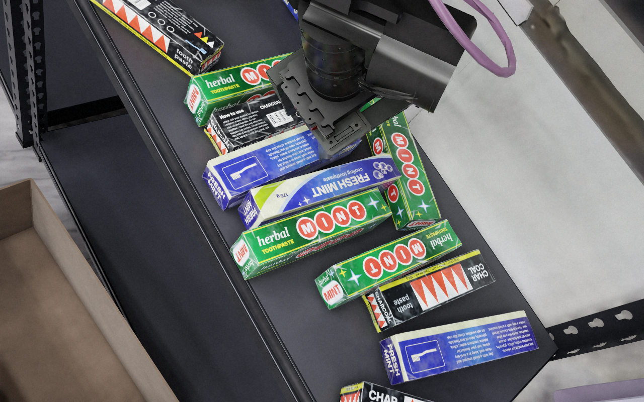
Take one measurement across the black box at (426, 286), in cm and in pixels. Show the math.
True size ≈ 4.5 cm
Endpoints: (420, 270), (436, 307)
Apparent size = √((436 − 420)² + (307 − 270)²) = 40 px
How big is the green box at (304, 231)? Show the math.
True size ≈ 18.7 cm
Endpoints: (234, 260), (384, 200)
Apparent size = √((384 − 234)² + (260 − 200)²) = 162 px
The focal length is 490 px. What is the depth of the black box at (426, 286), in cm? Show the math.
Depth = focal length × true size / apparent size = 490 × 4.5 / 40 = 55.1 cm
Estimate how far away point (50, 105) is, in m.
1.132
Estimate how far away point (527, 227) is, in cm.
65.0
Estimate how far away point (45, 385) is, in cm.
97.0
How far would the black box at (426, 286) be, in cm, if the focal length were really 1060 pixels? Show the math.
Depth = focal length × true size / apparent size = 1060 × 4.5 / 40 = 119.2 cm
